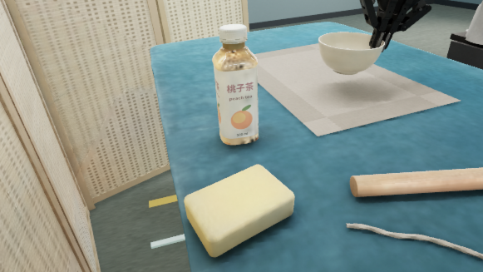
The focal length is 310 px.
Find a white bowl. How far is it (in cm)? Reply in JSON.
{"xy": [341, 60], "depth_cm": 55.3}
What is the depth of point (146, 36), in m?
1.257
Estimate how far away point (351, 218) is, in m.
0.346
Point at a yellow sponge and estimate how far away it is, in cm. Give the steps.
Location: (247, 194)
Edge pixels: (194, 230), (280, 182)
Apparent size = √((280 − 194)² + (230 − 182)²) = 98 px
Real size ≈ 11.0 cm
Distance = focal length × real size ÷ apparent size = 310 × 11.0 ÷ 98 = 34.8 cm
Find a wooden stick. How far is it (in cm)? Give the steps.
Location: (481, 176)
Edge pixels: (420, 171), (422, 192)
Apparent size = √((422 − 420)² + (192 − 171)²) = 21 px
Real size ≈ 2.5 cm
Distance = focal length × real size ÷ apparent size = 310 × 2.5 ÷ 21 = 36.9 cm
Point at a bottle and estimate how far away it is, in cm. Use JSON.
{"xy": [235, 61], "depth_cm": 42.6}
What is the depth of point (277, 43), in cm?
97.6
